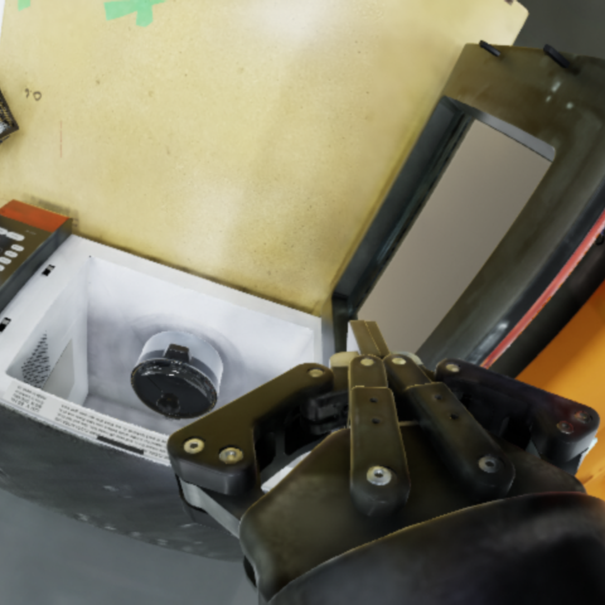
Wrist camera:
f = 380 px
The alignment correction needed for the dark pot lid at 195,392 in the gripper's frame is 6.2 inches to the left and 7.8 inches down.
The alignment correction needed for the grey pot at 180,347 in the gripper's frame is 6.7 inches to the left and 5.3 inches down.
The alignment correction needed for the spot at pixel 34,405 in the gripper's frame is 10.0 inches to the left and 4.0 inches down.
The alignment correction needed for the spot at pixel 445,130 in the gripper's frame is 5.0 inches to the right and 4.9 inches up.
The alignment correction needed for the spot at pixel 32,390 in the gripper's frame is 10.4 inches to the left and 3.7 inches down.
Along the gripper's pointing direction, the dark pot lid at 195,392 lies ahead of the fingertips by 9.8 inches.
